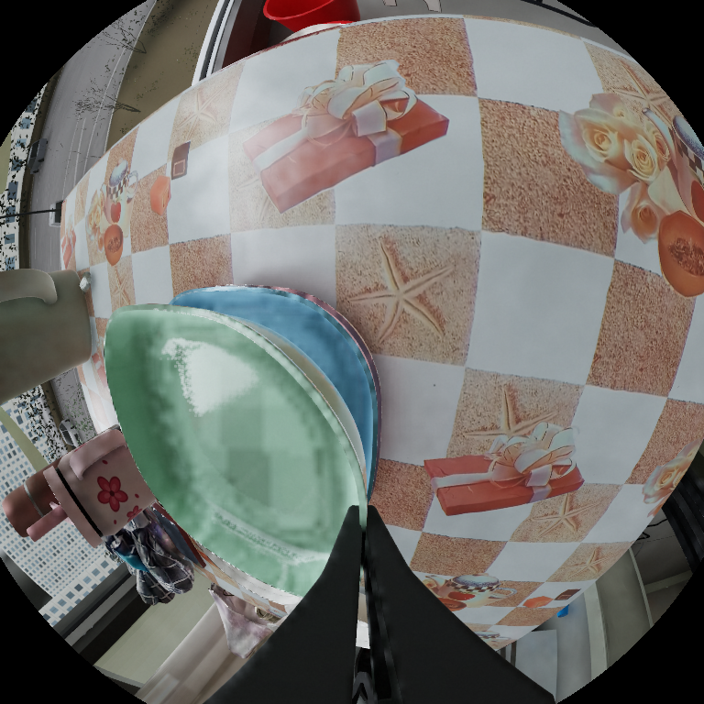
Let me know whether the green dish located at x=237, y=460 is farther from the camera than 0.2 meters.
nope
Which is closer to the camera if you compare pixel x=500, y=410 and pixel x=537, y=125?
pixel x=537, y=125
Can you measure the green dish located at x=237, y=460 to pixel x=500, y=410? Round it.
0.13 meters
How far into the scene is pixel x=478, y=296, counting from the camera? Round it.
0.11 meters
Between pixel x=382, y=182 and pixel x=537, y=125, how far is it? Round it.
0.08 meters
